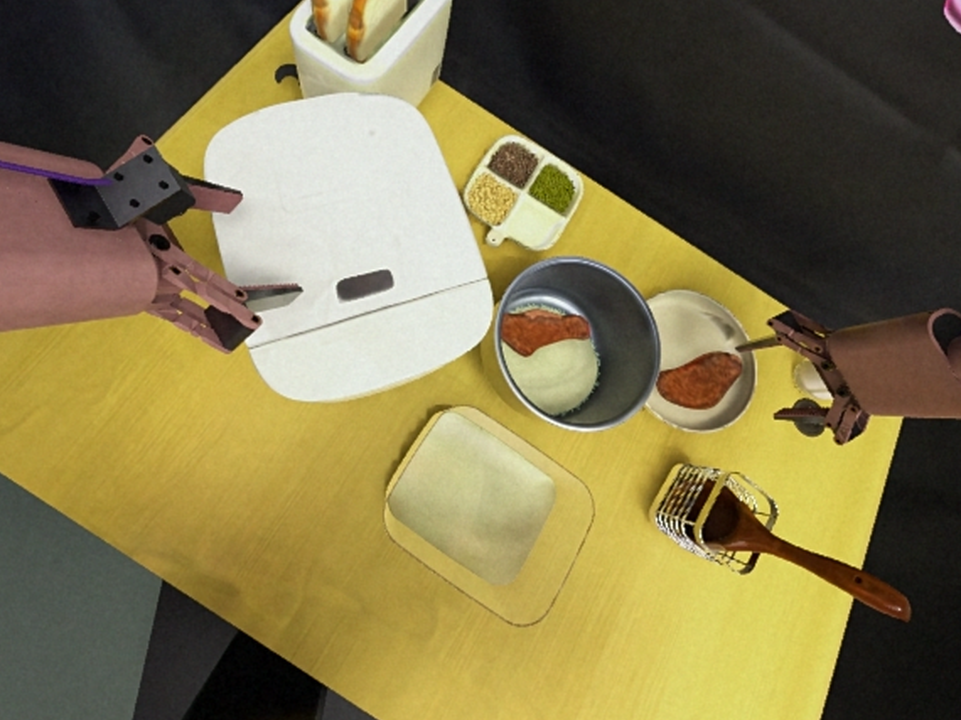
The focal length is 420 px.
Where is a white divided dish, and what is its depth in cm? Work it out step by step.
Location: (535, 231)
Edge pixels: (475, 169), (564, 229)
Size in pixels = sqrt((564 - 475)**2 + (229 - 169)**2) = 107 px
Actual size ~ 16.3 cm
Distance from the camera = focal length * actual size / size in pixels = 420 * 16.3 / 107 = 64.0 cm
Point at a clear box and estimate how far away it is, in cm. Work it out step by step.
Location: (506, 604)
Edge pixels: (404, 457), (571, 568)
Size in pixels = sqrt((571 - 404)**2 + (568 - 457)**2) = 201 px
Actual size ~ 21.4 cm
Distance from the camera = focal length * actual size / size in pixels = 420 * 21.4 / 201 = 44.7 cm
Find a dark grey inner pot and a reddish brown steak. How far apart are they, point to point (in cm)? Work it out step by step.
Dark grey inner pot: at (611, 322), depth ~ 57.7 cm
Reddish brown steak: at (708, 373), depth ~ 61.1 cm
Gap across the image ~ 17.5 cm
Depth gap = 61.1 - 57.7 = 3.4 cm
Straight-line distance = sqrt(gap across the image**2 + depth gap**2) = sqrt(17.5**2 + 3.4**2) = 17.8 cm
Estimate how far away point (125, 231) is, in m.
0.20
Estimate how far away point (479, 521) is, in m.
0.50
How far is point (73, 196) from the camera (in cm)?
18.7
